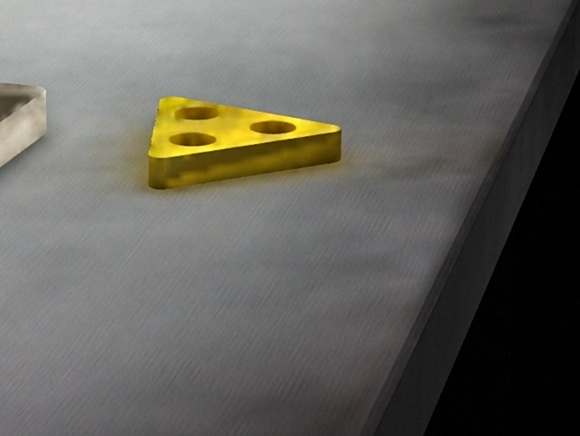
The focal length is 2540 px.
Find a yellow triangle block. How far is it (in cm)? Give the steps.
Pixel: (202, 147)
Opposite edges: (150, 143), (341, 143)
Span in pixels = 341 − 150 = 191 px
True span ≈ 4.8 cm
Distance = focal length × true span ÷ span in pixels = 2540 × 4.8 ÷ 191 = 63.8 cm
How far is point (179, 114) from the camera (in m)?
0.638
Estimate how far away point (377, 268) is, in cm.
54.8
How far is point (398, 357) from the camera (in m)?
0.499
